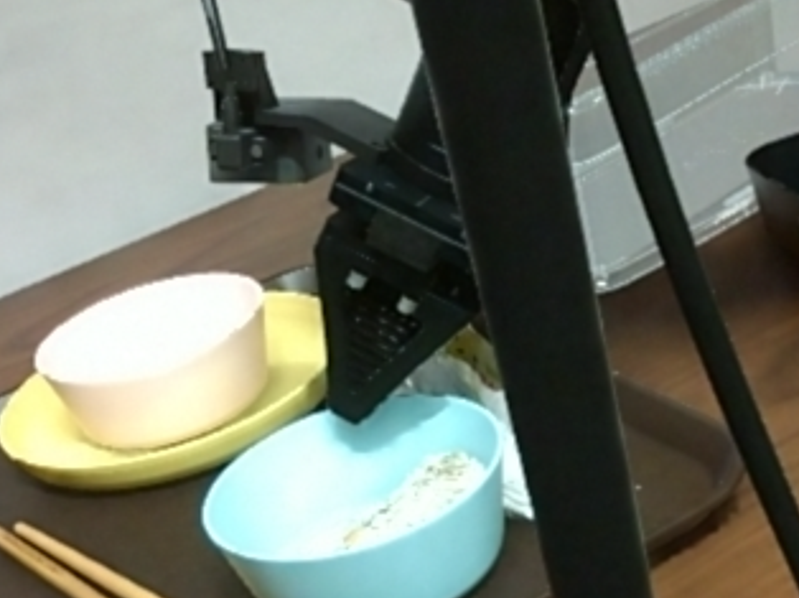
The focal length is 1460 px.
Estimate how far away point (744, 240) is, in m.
0.797
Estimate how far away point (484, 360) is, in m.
0.703
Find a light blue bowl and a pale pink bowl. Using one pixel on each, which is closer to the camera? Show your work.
Light blue bowl: at (291, 510), depth ≈ 61.2 cm
Pale pink bowl: at (189, 382), depth ≈ 70.4 cm
Depths: 61.2 < 70.4
Answer: light blue bowl
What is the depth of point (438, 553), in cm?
52.7
